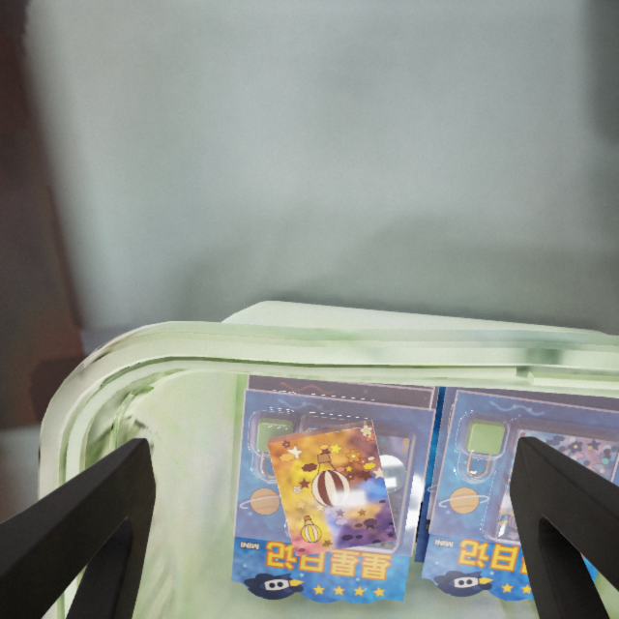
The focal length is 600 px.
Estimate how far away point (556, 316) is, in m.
0.370
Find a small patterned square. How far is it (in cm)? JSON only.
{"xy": [335, 500], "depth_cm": 30.2}
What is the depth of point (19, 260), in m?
0.376
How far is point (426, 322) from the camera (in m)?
0.328
